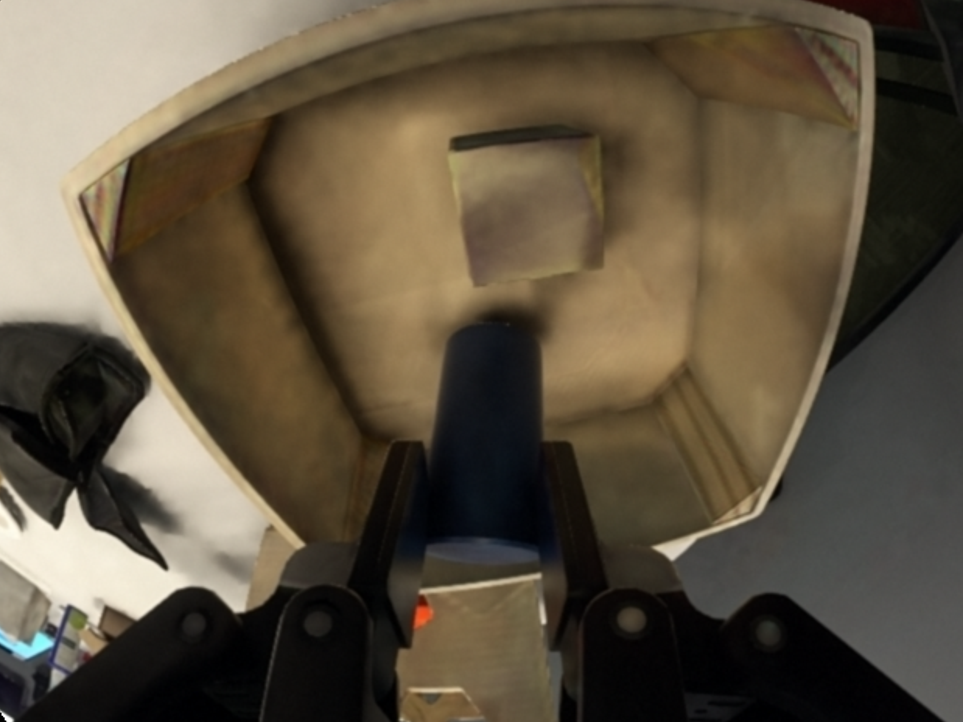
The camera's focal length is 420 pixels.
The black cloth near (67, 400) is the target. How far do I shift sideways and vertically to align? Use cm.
15.2 centimeters to the left; 0.5 centimeters up
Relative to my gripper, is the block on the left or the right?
right
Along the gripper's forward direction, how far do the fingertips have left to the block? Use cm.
1.4 centimeters
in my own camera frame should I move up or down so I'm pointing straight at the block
up
